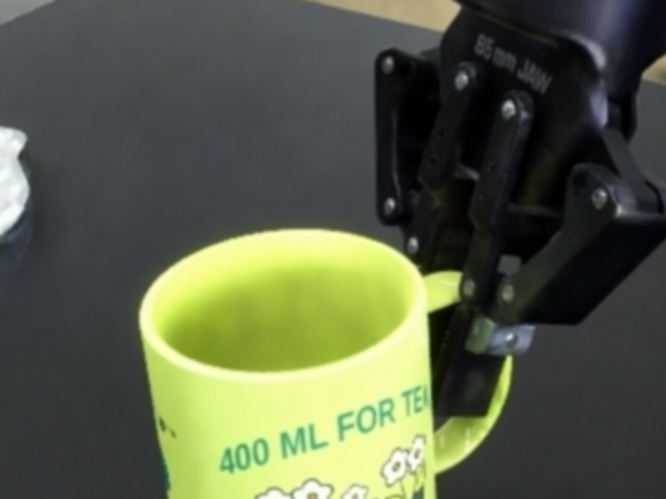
(1) For the log: distance between the spot at pixel (388,303) and the yellow green mug at pixel (334,457)? Tell me briefly.
Solution: roughly 6.5 centimeters
(2) For the log: distance between the spot at pixel (26,81) and the spot at pixel (285,477)? Tell me briefly.
Solution: roughly 51.7 centimeters
(3) For the log: distance between the spot at pixel (189,158) and the spot at pixel (654,239)? Tell me briefly.
Solution: roughly 41.7 centimeters
(4) For the log: distance between the spot at pixel (255,81) and the spot at pixel (474,107)? Tell me briefly.
Solution: roughly 43.3 centimeters
